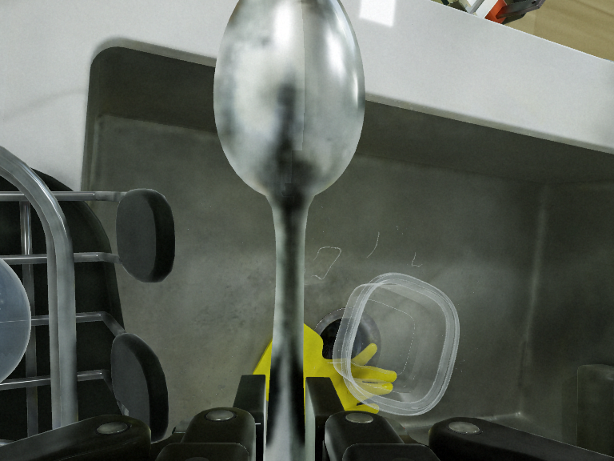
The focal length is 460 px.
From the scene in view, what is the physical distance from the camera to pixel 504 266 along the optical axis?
2.514ft

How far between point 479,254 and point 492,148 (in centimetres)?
25.3

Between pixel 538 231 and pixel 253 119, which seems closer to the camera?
pixel 253 119

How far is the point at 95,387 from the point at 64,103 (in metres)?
0.174

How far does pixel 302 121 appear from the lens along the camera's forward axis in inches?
4.20

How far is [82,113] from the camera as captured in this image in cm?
26.6

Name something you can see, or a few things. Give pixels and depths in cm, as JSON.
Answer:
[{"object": "metal spoon", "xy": [309, 136], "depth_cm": 10.8}, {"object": "dish rack", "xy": [143, 366], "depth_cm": 16.4}, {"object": "clear plastic container", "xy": [385, 334], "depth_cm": 66.5}, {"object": "sink caddy", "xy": [591, 378], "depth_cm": 65.2}]

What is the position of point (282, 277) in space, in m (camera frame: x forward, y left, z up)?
(0.118, 0.006, -0.012)

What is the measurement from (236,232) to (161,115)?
0.542 feet

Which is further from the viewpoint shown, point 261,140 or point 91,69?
point 91,69

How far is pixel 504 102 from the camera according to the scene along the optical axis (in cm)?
41.9

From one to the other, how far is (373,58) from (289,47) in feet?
0.891

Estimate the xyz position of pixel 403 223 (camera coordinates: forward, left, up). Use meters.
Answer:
(0.673, -0.138, 0.010)

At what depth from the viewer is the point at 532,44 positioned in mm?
429

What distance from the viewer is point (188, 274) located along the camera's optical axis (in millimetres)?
536

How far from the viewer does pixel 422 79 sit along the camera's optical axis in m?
0.377

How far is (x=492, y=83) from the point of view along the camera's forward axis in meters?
0.411

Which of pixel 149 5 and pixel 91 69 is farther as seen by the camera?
pixel 91 69
